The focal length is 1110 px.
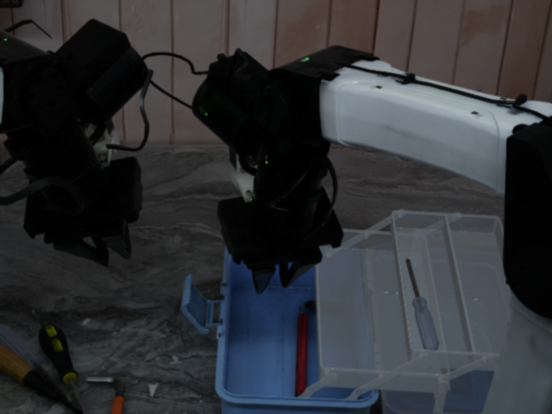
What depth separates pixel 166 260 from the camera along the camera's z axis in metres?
1.336

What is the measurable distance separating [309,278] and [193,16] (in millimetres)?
424

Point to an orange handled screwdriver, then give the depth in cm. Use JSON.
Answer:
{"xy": [17, 369], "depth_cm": 114.2}

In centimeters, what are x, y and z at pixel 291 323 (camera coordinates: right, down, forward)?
(1.8, 13.0, 124.9)

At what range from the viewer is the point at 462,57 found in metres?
1.568

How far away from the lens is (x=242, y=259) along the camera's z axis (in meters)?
0.970

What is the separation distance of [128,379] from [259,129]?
15.54 inches

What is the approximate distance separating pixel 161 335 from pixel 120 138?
0.444 m

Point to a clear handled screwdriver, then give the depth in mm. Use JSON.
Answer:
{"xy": [424, 317], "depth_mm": 1090}

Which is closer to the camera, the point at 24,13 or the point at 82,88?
the point at 82,88

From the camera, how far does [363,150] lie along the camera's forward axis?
1.567 m

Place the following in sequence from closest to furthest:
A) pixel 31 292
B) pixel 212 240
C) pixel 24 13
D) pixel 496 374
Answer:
pixel 496 374 → pixel 31 292 → pixel 212 240 → pixel 24 13

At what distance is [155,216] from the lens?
1409 millimetres

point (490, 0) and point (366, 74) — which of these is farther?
point (490, 0)

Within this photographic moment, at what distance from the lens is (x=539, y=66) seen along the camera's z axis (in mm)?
1587

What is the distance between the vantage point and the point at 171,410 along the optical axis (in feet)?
3.719

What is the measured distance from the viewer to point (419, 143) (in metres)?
0.795

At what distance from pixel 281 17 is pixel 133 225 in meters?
0.358

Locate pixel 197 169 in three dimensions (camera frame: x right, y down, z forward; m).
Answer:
(-0.107, -0.051, 1.505)
